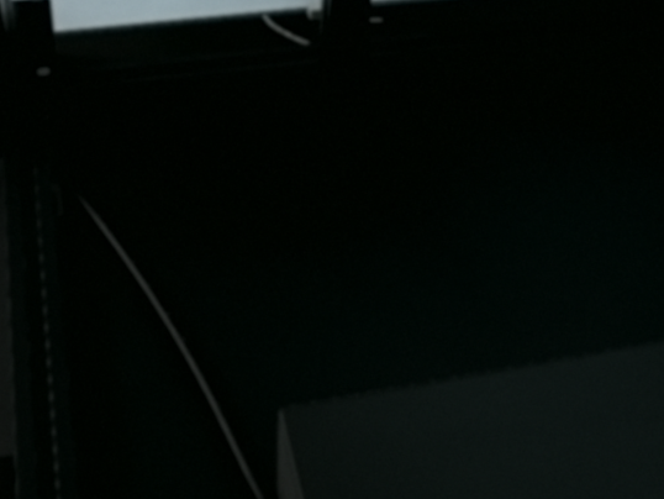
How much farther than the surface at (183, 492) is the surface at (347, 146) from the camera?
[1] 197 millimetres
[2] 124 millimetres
1
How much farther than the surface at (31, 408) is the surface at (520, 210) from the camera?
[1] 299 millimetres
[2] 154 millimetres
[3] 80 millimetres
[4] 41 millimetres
2
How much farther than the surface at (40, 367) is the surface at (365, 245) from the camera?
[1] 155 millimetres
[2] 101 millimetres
2
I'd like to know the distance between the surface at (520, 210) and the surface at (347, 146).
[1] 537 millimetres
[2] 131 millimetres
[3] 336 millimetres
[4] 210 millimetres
2
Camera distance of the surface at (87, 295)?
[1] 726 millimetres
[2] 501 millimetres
1
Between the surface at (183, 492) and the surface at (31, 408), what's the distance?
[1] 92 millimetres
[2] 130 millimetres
1
